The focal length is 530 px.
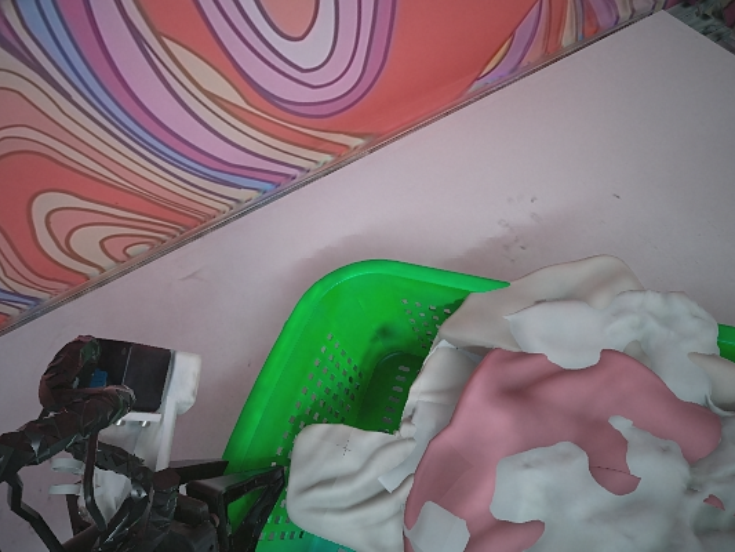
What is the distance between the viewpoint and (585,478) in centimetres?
26.2

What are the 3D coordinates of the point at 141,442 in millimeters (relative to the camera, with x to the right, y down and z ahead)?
(-110, 81, 255)

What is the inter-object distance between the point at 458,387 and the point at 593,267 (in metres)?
0.113

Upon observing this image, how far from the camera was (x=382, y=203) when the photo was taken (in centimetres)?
54.3

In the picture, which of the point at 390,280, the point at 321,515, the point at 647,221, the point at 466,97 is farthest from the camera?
the point at 466,97

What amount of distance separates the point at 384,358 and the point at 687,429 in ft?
0.761

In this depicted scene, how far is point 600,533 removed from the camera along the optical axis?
0.247m

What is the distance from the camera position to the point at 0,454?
0.119 m

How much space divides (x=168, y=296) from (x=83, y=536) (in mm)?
315

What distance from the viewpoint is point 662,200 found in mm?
485

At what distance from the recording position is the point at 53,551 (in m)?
0.222

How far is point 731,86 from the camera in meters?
0.536

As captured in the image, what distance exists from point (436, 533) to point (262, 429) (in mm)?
128

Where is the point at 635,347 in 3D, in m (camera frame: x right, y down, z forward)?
(0.151, 0.040, 0.307)

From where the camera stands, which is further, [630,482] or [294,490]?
[294,490]

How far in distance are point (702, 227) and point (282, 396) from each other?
1.250ft

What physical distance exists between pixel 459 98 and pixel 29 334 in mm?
536

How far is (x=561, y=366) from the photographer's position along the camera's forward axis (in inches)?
12.05

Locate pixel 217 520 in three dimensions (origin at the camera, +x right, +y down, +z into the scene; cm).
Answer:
(-7.3, 11.9, 25.6)

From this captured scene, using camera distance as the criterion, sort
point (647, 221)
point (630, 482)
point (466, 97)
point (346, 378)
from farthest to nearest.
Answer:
point (466, 97), point (647, 221), point (346, 378), point (630, 482)

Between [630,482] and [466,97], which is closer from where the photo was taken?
[630,482]

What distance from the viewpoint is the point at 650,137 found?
0.523m

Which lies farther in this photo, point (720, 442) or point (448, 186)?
point (448, 186)
